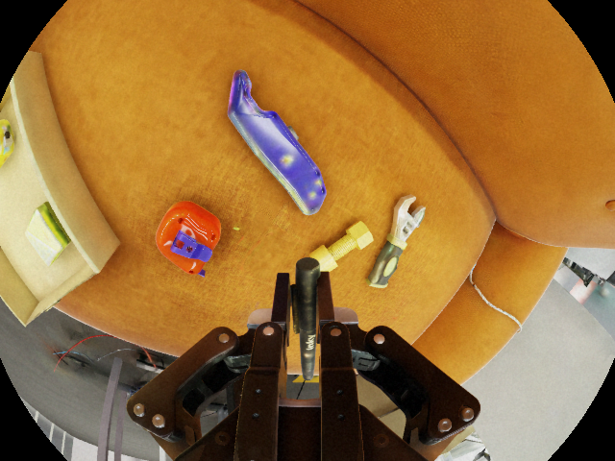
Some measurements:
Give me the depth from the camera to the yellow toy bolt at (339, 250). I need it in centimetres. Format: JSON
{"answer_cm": 23}
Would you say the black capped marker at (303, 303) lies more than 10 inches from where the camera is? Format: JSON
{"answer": false}
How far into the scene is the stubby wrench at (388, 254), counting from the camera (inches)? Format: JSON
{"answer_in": 10}
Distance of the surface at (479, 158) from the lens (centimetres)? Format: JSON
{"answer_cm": 23}
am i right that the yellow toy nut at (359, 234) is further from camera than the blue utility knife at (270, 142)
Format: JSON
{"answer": true}
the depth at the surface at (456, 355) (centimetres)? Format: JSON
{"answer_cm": 40}
